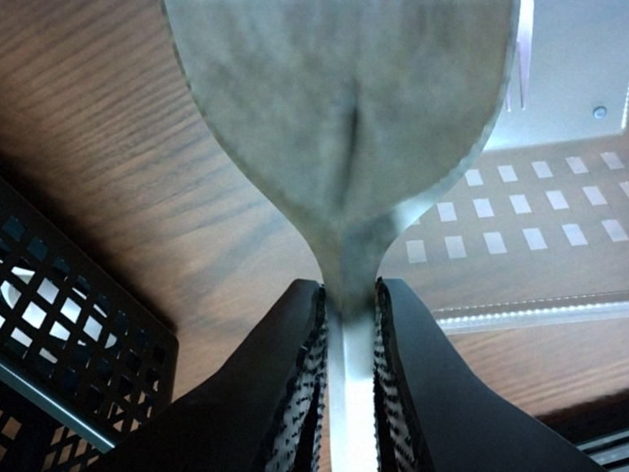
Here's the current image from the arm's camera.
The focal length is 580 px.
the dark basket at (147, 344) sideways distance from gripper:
10 centimetres to the left.
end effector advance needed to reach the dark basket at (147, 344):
12 centimetres.
